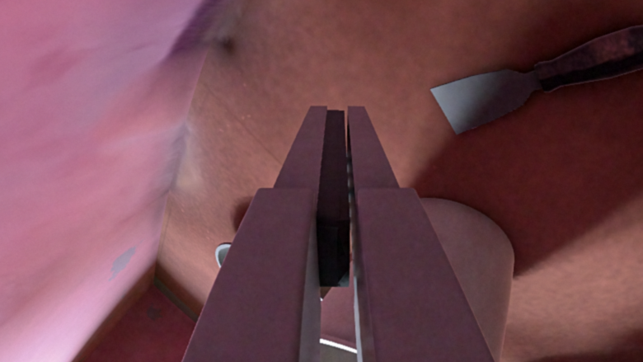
**Question:** Relative to where the hand is now, is the scraper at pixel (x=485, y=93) left or right?
**Answer:** right

**Question:** How far does the spot at pixel (x=642, y=142) sit from the gripper fingertips?
**Answer:** 10.8 inches

**Question:** How far is the scraper in front of your fingers, counting only the direction they point?
**Answer:** 6.8 inches

